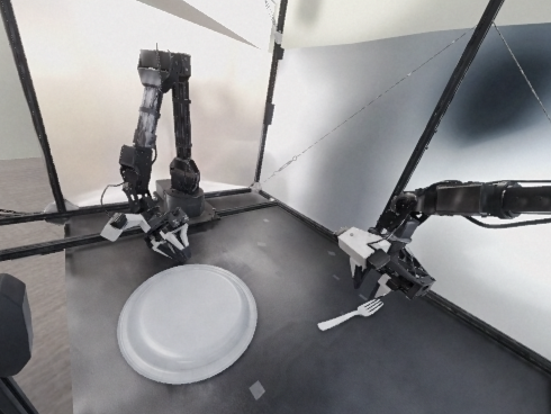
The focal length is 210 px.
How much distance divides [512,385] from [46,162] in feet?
3.772

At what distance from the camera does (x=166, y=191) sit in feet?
2.075

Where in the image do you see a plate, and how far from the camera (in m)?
[189, 339], 0.333 m

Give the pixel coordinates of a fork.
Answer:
[366,313]

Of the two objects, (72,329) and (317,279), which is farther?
(317,279)

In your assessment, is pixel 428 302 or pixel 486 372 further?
pixel 428 302

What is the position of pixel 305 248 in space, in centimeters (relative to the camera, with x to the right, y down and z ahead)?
(8.7, 14.4, 70.7)

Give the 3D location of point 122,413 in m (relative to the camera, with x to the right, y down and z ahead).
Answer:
(-0.208, 0.279, 0.243)

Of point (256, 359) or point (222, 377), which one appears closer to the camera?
point (222, 377)

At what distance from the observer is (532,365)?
0.493 m

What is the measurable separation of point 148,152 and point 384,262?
1.748 feet

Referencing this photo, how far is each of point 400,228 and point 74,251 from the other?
0.719 m

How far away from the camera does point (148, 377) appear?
0.927ft

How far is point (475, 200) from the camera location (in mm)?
270

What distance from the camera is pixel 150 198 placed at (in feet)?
1.647

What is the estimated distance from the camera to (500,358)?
0.489 meters

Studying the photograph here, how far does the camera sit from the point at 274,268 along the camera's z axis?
58.0 centimetres

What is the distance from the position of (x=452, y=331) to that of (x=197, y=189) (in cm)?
76.7

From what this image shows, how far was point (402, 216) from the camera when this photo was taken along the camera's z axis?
1.205 ft
